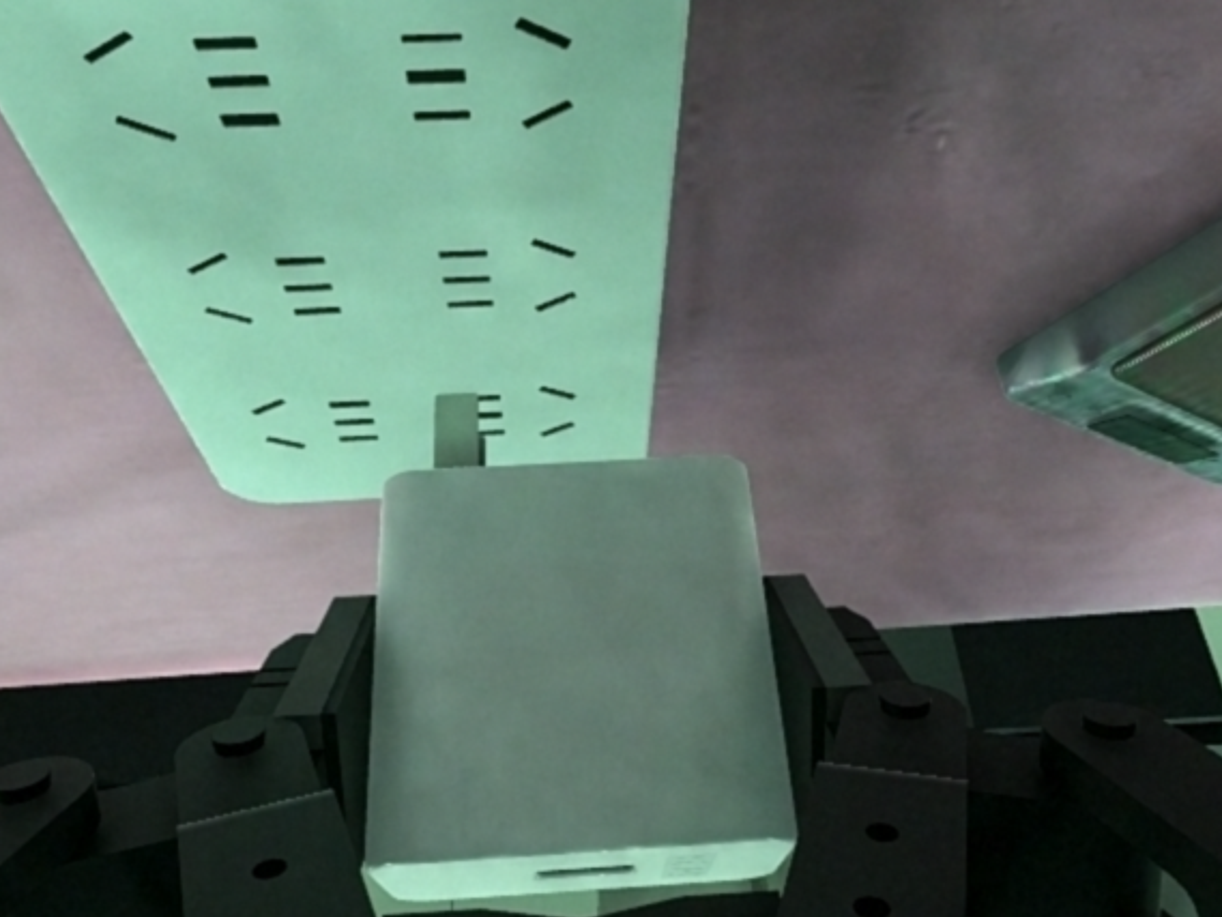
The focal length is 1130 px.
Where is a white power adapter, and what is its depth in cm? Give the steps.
Location: (653, 746)
Edges: (580, 462), (580, 891)
Apparent span = 891 - 462 = 429 px
Real span ≈ 5.4 cm
Distance = focal length · real span / apparent span = 1130 · 5.4 / 429 = 14.2 cm
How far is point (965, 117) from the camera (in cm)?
20.3
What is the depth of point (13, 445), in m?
0.27
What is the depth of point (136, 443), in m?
0.28
